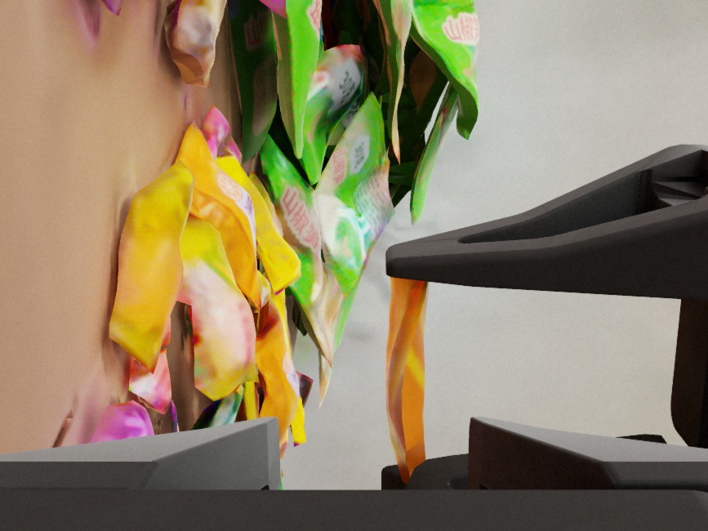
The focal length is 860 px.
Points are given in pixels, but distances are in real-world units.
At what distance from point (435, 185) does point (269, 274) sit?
0.423 meters

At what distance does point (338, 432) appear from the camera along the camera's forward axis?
36.62 inches

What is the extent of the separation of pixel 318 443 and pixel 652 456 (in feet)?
2.878

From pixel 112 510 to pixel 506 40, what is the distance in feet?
2.363

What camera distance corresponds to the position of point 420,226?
81.8cm

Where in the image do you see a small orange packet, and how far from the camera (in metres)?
(410, 394), 0.168 metres

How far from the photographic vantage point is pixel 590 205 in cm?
18.7

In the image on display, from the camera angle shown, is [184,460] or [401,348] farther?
[401,348]

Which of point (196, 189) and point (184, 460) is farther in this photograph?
point (196, 189)

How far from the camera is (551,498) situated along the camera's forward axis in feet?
0.231

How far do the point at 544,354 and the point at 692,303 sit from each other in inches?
28.56

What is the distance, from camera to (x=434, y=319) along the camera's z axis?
0.871 meters

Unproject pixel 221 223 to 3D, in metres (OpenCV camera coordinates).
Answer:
(-0.051, -0.016, 0.332)

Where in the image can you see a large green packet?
[349,198]

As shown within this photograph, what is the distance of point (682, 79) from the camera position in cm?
80.3

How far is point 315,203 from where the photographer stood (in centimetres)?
52.5

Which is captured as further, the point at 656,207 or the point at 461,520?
the point at 656,207

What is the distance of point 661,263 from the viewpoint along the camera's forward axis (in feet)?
0.491

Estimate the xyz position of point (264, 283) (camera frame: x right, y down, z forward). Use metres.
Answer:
(-0.039, 0.008, 0.379)
